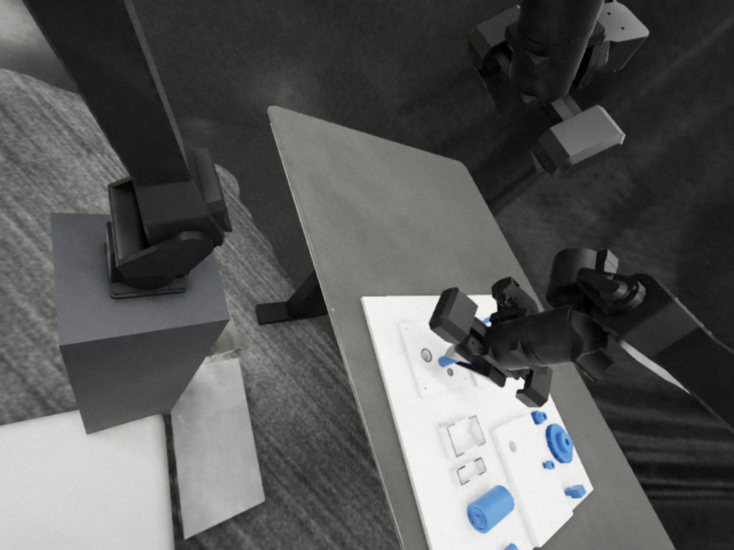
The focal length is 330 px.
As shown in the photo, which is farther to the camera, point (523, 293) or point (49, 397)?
point (49, 397)

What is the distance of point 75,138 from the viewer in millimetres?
1173

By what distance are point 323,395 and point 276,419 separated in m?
0.182

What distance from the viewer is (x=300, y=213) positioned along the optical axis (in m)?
0.522

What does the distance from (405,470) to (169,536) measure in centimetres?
56.1

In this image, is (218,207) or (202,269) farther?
(202,269)

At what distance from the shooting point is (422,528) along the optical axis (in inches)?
15.04

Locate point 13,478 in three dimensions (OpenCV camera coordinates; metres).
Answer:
(-0.595, 0.344, 0.597)

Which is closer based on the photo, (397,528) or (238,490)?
(397,528)

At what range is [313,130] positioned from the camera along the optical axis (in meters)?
0.646

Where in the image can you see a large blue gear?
[555,437]

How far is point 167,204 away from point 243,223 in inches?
46.01

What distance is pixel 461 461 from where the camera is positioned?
17.66 inches

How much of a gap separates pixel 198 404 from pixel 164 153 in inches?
35.15

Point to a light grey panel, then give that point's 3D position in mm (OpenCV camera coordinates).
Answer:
(218, 479), at (-377, 528, 875)

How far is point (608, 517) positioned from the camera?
1.839 ft

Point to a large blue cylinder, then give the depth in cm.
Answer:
[484,508], 39.6 cm

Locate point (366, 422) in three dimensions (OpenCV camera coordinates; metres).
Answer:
(0.001, 0.183, 0.410)

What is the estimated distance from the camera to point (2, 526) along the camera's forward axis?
566 mm

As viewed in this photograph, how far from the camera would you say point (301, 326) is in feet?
4.176
